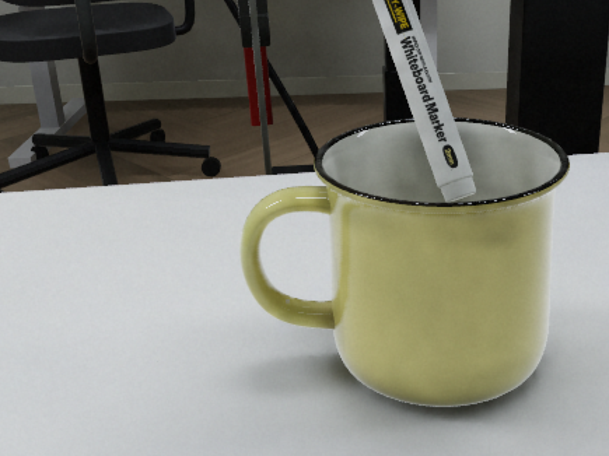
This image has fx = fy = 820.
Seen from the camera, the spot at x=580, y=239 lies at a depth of 42.9cm.
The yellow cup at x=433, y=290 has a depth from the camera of 28.6cm.
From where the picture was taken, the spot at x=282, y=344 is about 36.0cm away.
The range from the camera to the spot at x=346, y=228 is 29.9cm.
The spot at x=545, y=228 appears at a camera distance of 29.3cm.
